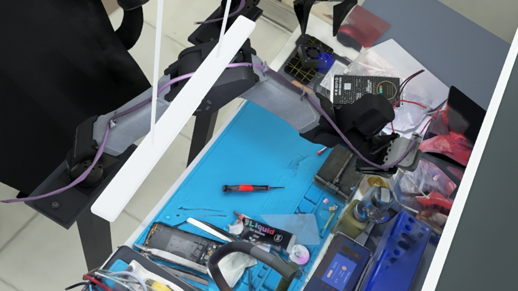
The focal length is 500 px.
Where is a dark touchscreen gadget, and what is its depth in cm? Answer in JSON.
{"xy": [334, 279], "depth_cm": 98.3}
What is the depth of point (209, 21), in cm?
113.6
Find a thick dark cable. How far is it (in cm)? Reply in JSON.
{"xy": [221, 252], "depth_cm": 79.6}
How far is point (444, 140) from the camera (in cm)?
117.1
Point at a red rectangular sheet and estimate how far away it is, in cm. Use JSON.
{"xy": [349, 33], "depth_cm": 142.6}
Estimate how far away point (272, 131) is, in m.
1.185
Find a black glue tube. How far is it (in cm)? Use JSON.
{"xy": [264, 234], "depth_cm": 103.1}
